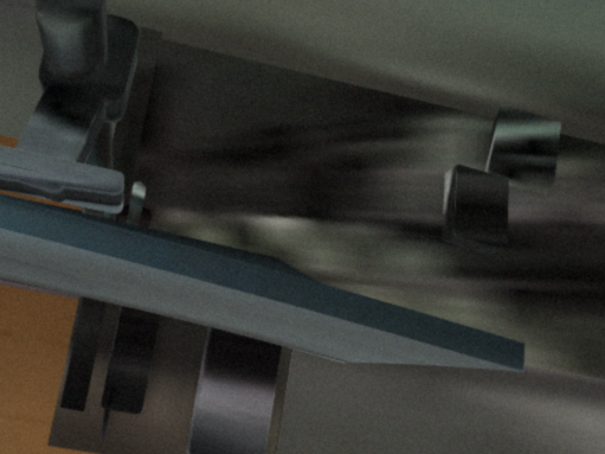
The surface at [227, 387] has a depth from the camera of one hundred ten centimetres.
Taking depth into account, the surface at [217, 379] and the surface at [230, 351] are five centimetres apart.
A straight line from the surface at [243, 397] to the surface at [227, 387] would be three centimetres long.
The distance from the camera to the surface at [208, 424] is one hundred eight centimetres.
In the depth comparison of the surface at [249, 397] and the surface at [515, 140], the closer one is the surface at [249, 397].
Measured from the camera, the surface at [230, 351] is one hundred eleven centimetres away.
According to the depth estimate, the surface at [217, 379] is one hundred ten centimetres from the camera.
